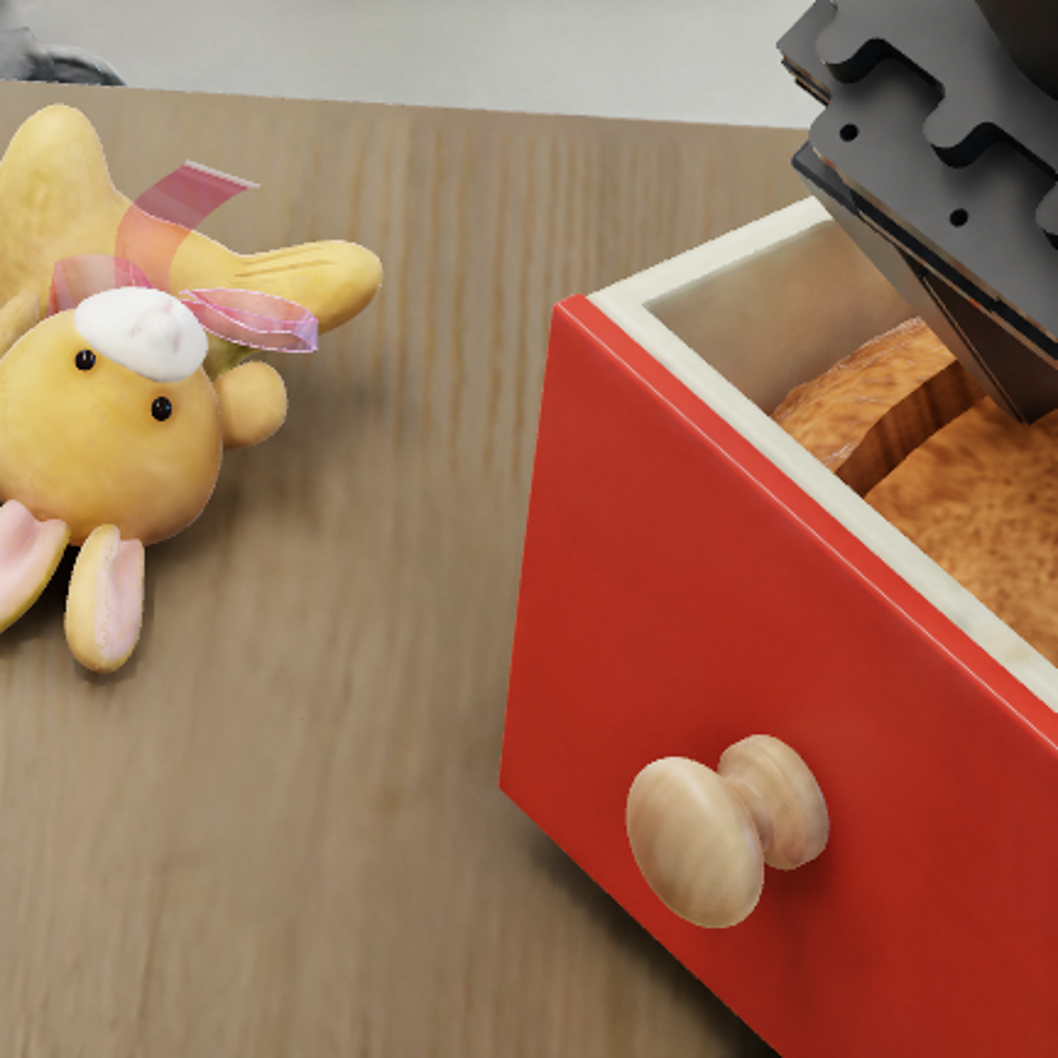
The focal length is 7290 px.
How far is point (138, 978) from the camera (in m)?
1.00
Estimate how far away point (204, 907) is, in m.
1.01
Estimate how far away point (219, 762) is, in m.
1.03
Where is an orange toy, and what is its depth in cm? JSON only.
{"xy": [84, 410], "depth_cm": 105.3}
